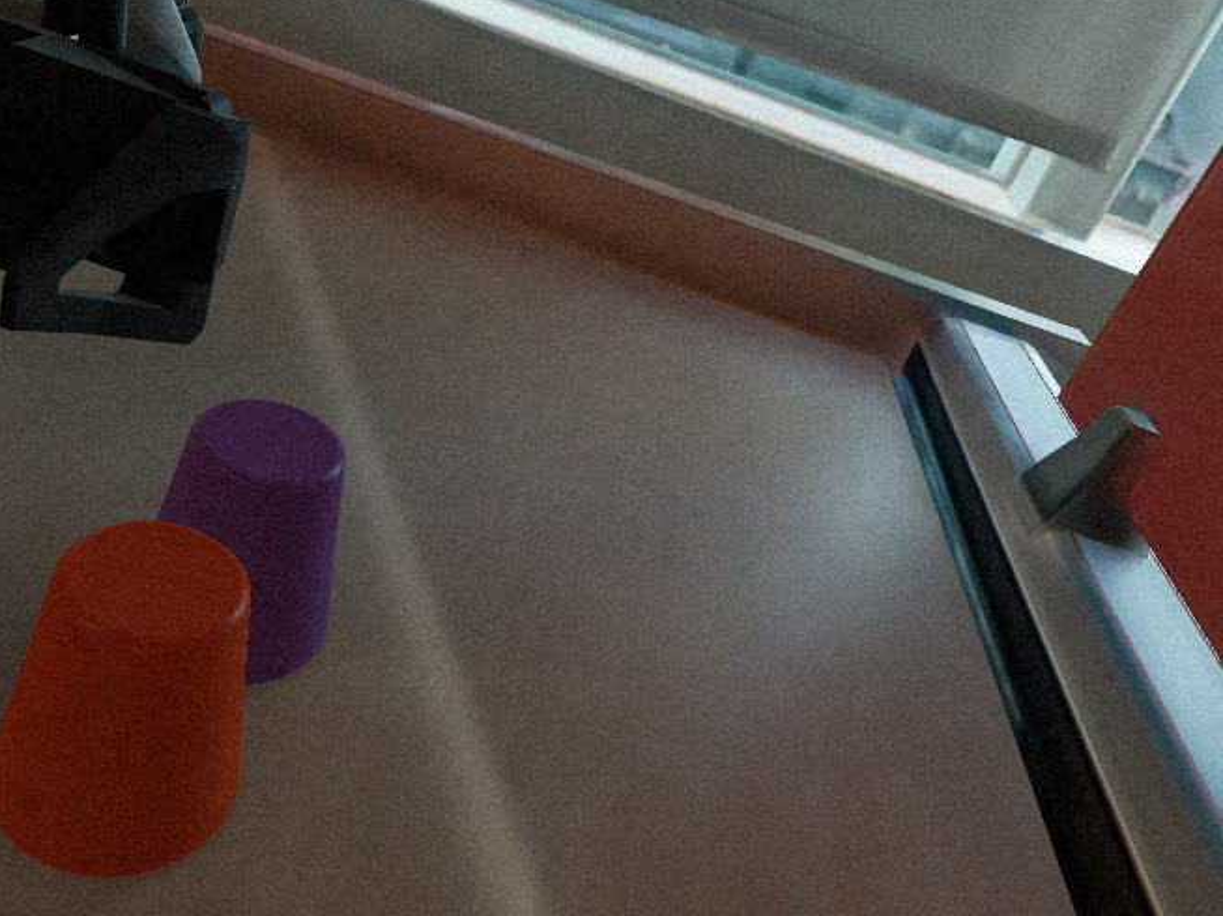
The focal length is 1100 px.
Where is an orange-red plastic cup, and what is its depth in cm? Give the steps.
Pixel: (118, 750)
Opposite edges: (77, 874), (198, 531)
Apparent size = sqrt((198 - 77)**2 + (874 - 531)**2) = 364 px
Actual size ~ 10.5 cm
Distance from the camera = focal length * actual size / apparent size = 1100 * 10.5 / 364 = 31.7 cm
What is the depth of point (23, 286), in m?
0.249
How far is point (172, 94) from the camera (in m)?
0.317
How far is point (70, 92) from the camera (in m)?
0.305
